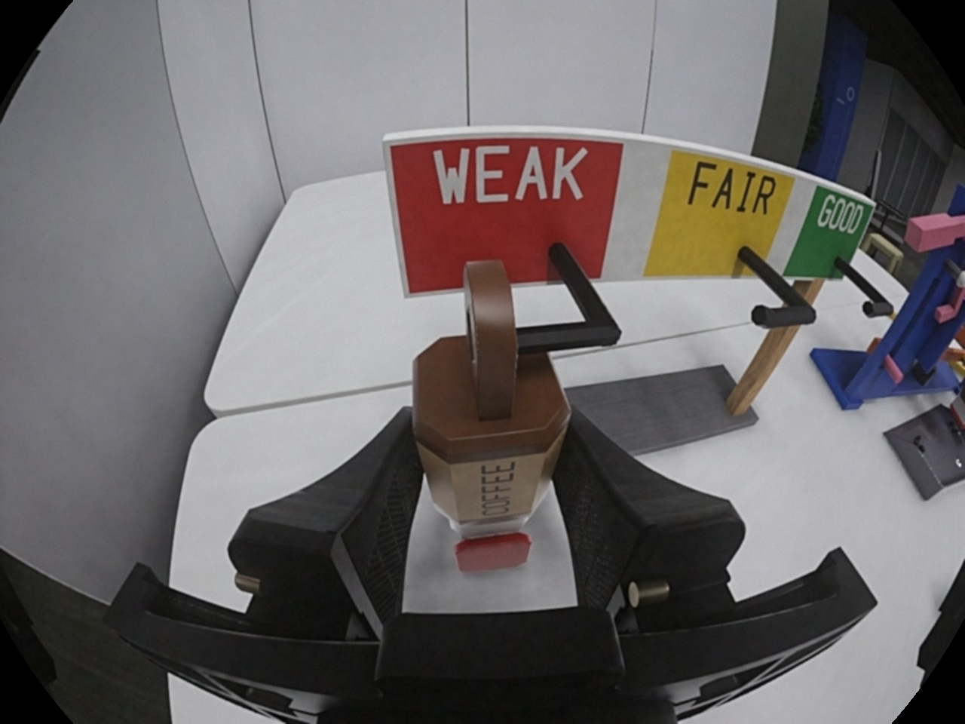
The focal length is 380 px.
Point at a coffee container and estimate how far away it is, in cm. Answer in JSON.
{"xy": [494, 439], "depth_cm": 8.6}
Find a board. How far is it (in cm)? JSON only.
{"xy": [644, 224], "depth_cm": 11.5}
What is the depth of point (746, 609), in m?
0.05
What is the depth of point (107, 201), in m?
0.17
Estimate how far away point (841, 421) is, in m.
0.23
